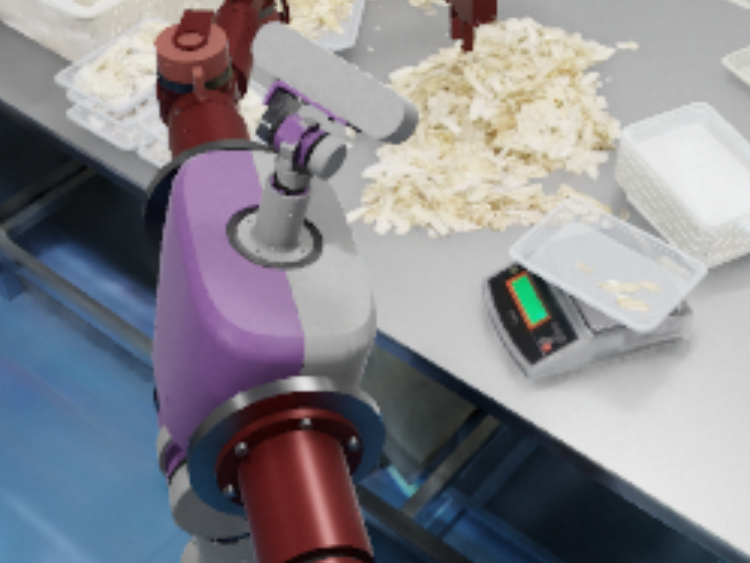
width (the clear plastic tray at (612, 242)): 0.24m.
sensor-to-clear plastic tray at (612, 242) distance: 1.68m.
